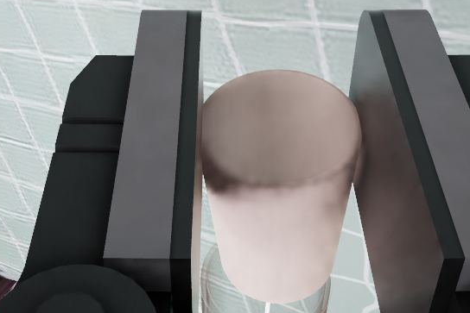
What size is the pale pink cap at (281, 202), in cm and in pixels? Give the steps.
True size: about 3.1 cm
Edge pixels: (281, 70), (281, 303)
Apparent size = 303 - 70 = 233 px
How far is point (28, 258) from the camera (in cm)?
6.4
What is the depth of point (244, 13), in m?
0.326
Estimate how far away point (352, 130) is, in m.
0.090
